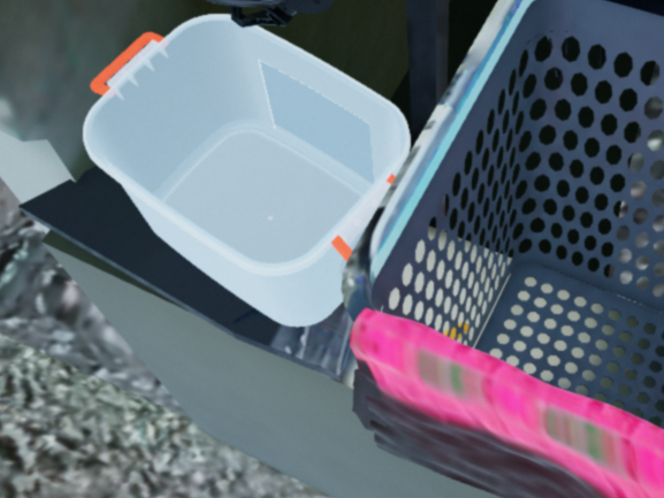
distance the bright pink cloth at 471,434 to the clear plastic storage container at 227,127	609 millimetres.
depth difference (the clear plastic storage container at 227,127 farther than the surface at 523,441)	539 millimetres.
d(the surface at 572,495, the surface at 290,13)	457 millimetres.
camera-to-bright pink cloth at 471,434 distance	565 millimetres.
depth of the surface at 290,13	742 millimetres.
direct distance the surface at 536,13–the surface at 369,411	334 millimetres.
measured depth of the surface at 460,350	489 millimetres.
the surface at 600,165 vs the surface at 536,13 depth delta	114 millimetres.
